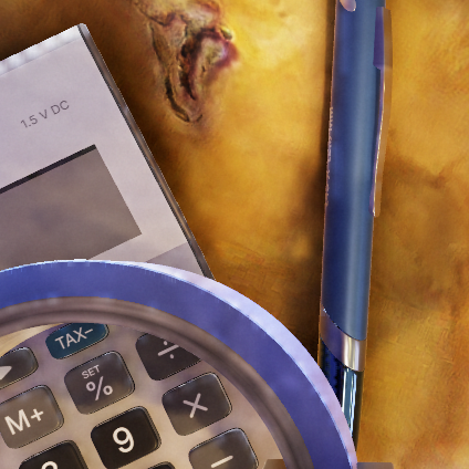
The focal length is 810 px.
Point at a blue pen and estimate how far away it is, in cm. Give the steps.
Location: (347, 263)
Opposite edges: (326, 183), (381, 186)
Size in pixels = √((381 - 326)² + (186 - 183)²) = 55 px
Physical size ≈ 1.3 cm
Distance from the camera = focal length × physical size / size in pixels = 810 × 1.3 / 55 = 19.1 cm
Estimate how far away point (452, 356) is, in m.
0.193
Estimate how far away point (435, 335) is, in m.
0.194
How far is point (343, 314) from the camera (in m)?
0.185
